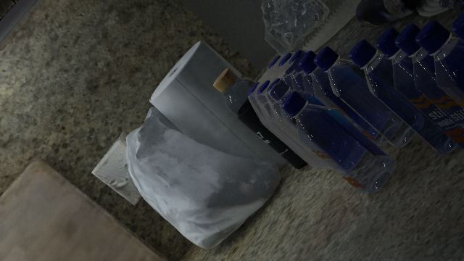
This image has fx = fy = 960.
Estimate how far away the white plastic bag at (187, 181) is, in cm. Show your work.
Physical span: about 27.2 cm
Edge pixels: (126, 153), (253, 212)
Apparent span = sqrt((253 - 126)^2 + (212 - 153)^2) = 140 px
Depth = focal length * physical span / apparent span = 960 * 27.2 / 140 = 186.5 cm
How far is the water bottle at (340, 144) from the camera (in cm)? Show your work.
Physical span: about 18.3 cm
Edge pixels: (286, 97), (384, 182)
Apparent span = sqrt((384 - 286)^2 + (182 - 97)^2) = 130 px
Depth = focal length * physical span / apparent span = 960 * 18.3 / 130 = 135.1 cm
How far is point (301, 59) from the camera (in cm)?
145.6
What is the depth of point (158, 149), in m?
1.811
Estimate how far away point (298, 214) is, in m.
1.578
